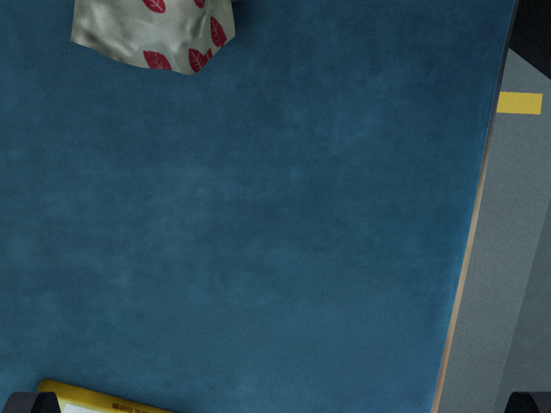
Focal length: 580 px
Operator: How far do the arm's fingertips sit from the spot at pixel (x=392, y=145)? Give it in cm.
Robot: The spot at pixel (x=392, y=145) is 31.3 cm away.
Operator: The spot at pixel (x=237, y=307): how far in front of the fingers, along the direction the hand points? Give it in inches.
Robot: The spot at pixel (x=237, y=307): 11.2 in.
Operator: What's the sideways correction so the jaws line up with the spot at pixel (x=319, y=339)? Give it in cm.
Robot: 4.8 cm to the right.
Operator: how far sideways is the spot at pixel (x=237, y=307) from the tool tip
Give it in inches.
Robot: Estimate: 0.9 in to the left.
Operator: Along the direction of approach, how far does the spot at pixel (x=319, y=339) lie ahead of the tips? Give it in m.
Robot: The spot at pixel (x=319, y=339): 0.287 m.
